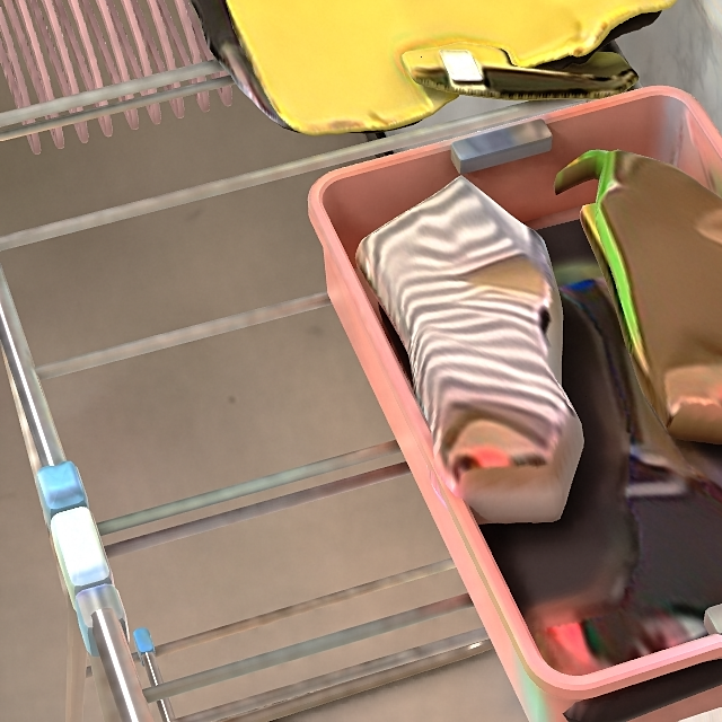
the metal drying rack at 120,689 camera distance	128 cm
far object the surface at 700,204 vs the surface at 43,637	the surface at 43,637
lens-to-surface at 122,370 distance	252 cm
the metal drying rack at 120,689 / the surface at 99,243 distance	140 cm
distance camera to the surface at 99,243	264 cm
